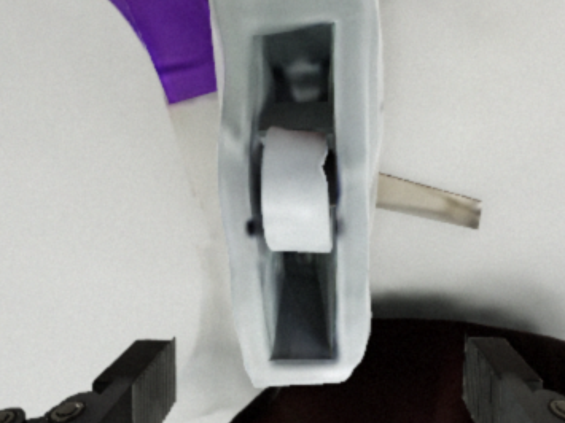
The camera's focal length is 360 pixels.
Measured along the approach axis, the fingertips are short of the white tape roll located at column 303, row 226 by 3.2 centimeters.
